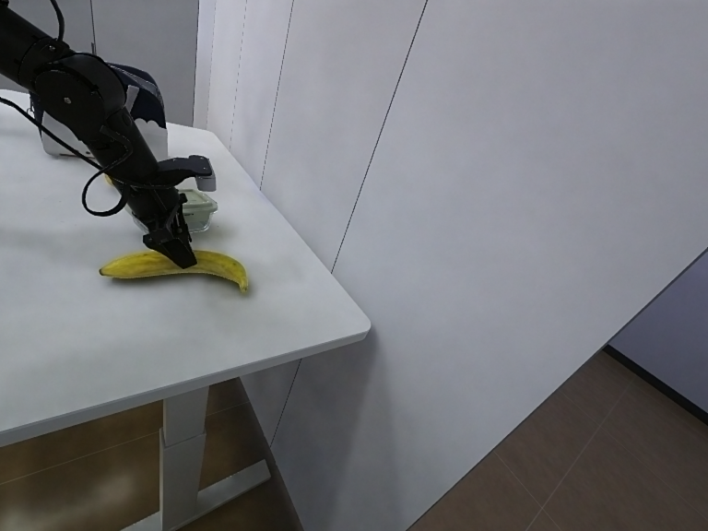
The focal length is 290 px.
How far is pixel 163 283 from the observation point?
17.63 inches

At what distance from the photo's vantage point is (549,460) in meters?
1.35

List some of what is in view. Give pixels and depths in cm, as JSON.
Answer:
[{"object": "yellow banana", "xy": [140, 268], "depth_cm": 42.4}]

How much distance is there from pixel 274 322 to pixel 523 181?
0.39m

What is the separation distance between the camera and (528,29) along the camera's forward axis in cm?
32.1

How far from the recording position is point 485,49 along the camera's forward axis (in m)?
0.36

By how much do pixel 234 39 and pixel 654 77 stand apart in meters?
1.22

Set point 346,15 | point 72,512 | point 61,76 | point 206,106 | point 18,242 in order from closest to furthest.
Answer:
point 61,76 < point 18,242 < point 346,15 < point 72,512 < point 206,106

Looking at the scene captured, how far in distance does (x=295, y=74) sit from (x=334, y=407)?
0.78 m

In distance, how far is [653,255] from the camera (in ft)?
0.86

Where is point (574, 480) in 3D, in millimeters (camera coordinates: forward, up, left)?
(1303, -960, -984)

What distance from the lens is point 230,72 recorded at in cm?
108.9

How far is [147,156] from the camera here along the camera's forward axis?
0.36 meters

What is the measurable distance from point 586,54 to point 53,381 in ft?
2.03

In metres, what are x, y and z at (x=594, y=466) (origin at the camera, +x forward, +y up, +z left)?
(1.407, -0.966, -1.157)

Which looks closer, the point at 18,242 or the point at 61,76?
the point at 61,76

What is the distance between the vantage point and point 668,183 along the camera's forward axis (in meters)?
0.25

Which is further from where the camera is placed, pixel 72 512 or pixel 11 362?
pixel 72 512
